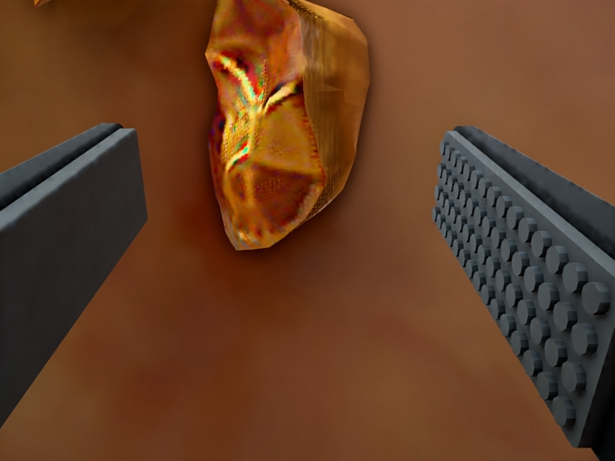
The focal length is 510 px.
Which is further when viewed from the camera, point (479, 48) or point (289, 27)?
point (479, 48)

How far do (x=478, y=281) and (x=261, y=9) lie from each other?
0.434 ft

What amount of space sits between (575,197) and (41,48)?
0.203 m

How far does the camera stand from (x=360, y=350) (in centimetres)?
22.0

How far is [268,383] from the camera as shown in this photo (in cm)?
21.7

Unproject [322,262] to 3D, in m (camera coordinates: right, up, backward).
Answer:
(0.006, -0.014, -0.216)

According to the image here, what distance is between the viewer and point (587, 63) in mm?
222

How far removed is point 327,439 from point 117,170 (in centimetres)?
17.1

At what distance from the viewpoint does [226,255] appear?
0.211 meters

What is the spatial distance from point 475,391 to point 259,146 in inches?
5.75

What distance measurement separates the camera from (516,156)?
8.2 cm

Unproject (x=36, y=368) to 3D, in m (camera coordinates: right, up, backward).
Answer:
(-0.034, -0.017, -0.063)

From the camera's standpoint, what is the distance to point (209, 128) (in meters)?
0.207

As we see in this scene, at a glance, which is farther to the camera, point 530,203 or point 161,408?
point 161,408

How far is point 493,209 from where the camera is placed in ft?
0.252

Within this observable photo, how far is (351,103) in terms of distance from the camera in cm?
19.8

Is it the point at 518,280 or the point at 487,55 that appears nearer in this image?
the point at 518,280

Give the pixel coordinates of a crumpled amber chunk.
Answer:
[315, 74]
